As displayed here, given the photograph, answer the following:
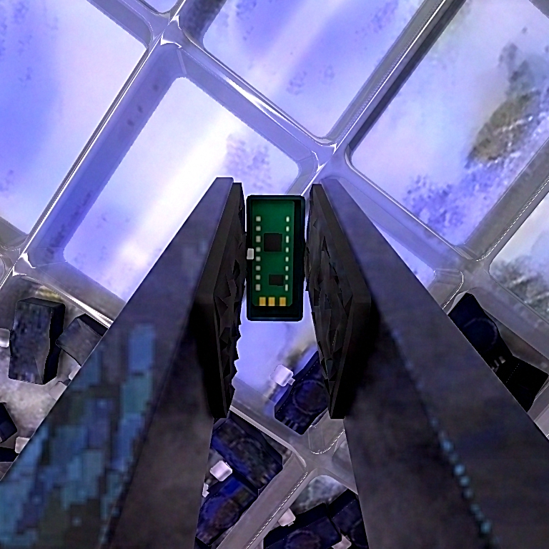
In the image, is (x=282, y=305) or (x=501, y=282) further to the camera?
(x=501, y=282)

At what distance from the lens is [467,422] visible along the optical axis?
0.073ft

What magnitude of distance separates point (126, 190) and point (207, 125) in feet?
0.134

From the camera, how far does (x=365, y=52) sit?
118mm

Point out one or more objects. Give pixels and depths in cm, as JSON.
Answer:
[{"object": "small green circuit board", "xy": [274, 283], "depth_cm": 8.3}]

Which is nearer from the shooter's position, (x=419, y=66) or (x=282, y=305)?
(x=282, y=305)

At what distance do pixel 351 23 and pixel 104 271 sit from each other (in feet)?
0.446

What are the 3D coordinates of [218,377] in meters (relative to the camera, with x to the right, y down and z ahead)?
(-0.007, 0.014, 0.041)

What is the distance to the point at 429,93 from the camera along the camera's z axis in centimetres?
12.0

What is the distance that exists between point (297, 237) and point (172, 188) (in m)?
0.066

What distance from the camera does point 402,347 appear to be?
28 millimetres

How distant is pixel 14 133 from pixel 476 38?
0.180 metres

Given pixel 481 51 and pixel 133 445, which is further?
pixel 481 51

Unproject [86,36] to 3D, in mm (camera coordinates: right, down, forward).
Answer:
(-70, -88, 115)

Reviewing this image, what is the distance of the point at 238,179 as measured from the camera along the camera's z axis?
0.123 meters

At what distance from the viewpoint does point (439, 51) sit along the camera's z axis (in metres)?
0.118

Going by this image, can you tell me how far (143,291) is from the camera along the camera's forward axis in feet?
0.113

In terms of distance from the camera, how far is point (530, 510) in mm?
18
